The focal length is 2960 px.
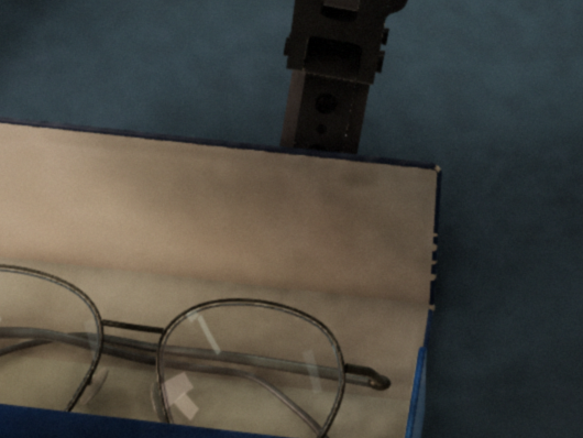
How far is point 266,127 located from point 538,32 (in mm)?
91

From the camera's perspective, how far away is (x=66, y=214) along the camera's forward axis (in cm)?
85.7

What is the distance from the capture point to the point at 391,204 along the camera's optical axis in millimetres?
835

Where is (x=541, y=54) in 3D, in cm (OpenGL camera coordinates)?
(7.7, 5.1, -91.3)

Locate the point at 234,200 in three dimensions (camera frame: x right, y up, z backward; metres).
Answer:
(-0.016, 0.005, -0.843)

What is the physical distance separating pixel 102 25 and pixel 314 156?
125 mm

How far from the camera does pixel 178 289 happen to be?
86.5 centimetres

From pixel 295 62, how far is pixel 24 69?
0.145 metres

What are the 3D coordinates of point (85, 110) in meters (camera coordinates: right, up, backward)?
(-0.063, 0.033, -0.906)

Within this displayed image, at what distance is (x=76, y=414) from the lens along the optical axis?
0.801 m

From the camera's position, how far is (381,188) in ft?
2.727

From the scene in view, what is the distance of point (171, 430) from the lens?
798mm

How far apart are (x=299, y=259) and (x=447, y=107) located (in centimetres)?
8.0

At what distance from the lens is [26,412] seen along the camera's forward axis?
2.632 ft

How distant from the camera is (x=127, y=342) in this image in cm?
85.1

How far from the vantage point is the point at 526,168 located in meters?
0.889

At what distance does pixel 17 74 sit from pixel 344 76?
0.498 ft
